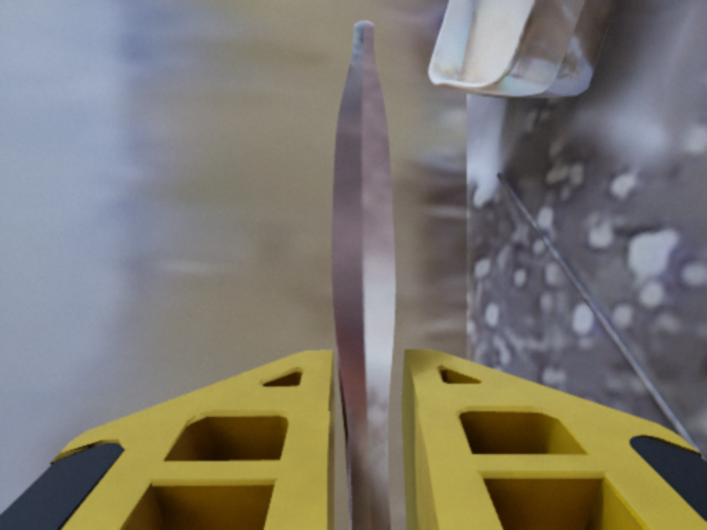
### Give the depth of point (356,443) relative to the camera. Measure in mm. Number only.
61

### Give the depth of the long thin grey stick at (616,338) relative to the camera. Measure in mm. Number only.
323

### Give the depth of point (588,35) relative to the camera. Measure in mm. Number only.
362

### Give the depth of point (376,454) relative to the camera. Measure in mm. Number only.
60

### Give the depth of point (536,385) relative to the camera. Measure in mm. Number only.
66

### Give the depth of point (483,425) relative to the camera. Measure in mm. Number only.
62

### Of point (470,57) and point (468,402), which sits deeper in the scene?
point (470,57)

